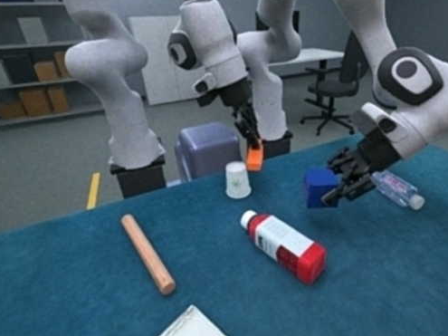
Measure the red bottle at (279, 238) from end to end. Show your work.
Real size ≈ 17.8 cm
Edges: (250, 217), (321, 270)
Apparent size = √((321 - 250)² + (270 - 217)²) = 89 px
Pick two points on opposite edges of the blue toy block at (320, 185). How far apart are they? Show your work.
Real size ≈ 8.2 cm
Edges: (320, 169), (320, 208)
Apparent size = 208 - 169 = 39 px
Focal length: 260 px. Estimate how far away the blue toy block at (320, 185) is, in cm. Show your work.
Distance = focal length × real size / apparent size = 260 × 8.2 / 39 = 54.7 cm
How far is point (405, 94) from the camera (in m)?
0.456
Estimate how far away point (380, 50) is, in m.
0.578
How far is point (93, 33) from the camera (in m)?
0.740
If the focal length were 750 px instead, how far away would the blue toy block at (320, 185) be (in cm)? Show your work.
Distance = focal length × real size / apparent size = 750 × 8.2 / 39 = 157.7 cm
